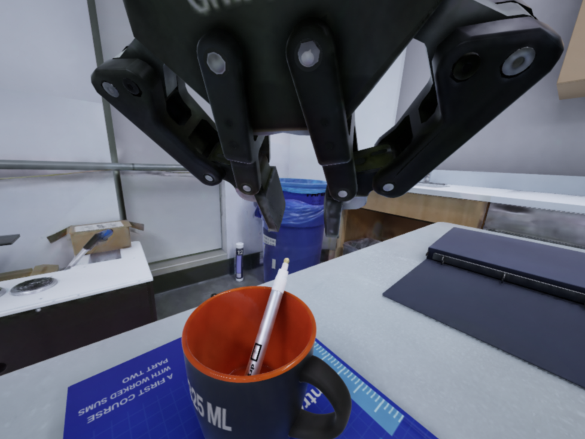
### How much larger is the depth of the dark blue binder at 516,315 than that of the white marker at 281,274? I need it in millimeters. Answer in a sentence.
From the viewpoint, the dark blue binder at 516,315 is farther than the white marker at 281,274 by approximately 183 millimeters.

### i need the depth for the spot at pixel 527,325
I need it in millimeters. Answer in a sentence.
By my estimate, the spot at pixel 527,325 is 349 millimeters from the camera.

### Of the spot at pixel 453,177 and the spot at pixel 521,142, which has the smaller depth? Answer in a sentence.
In the depth comparison of the spot at pixel 453,177 and the spot at pixel 521,142, the closer one is the spot at pixel 521,142.

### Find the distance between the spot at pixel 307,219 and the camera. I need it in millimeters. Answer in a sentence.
The camera sees the spot at pixel 307,219 at a depth of 1550 millimeters.

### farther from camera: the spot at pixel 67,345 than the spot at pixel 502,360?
Yes

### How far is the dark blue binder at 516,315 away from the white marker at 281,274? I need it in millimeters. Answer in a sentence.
The real-world distance between the dark blue binder at 516,315 and the white marker at 281,274 is approximately 432 millimeters.

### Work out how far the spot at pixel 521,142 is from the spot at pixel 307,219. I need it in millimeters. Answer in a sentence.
The straight-line distance between the spot at pixel 521,142 and the spot at pixel 307,219 is 1376 millimeters.

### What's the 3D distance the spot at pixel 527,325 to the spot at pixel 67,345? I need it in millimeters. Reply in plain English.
Straight-line distance, the spot at pixel 527,325 to the spot at pixel 67,345: 1365 millimeters.

